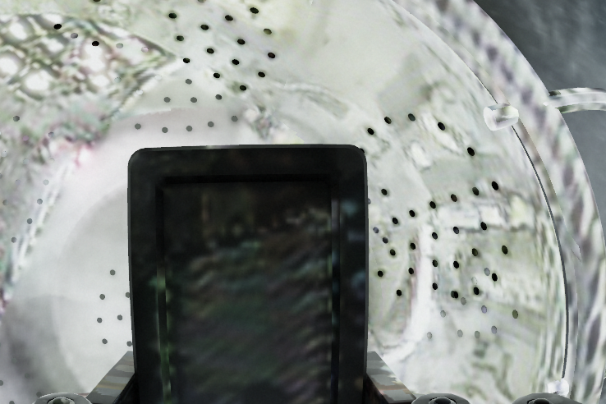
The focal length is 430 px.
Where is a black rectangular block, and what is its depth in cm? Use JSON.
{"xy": [218, 282], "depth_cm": 9.2}
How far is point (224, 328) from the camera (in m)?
0.092
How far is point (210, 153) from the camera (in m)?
0.090
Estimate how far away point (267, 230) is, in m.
0.092
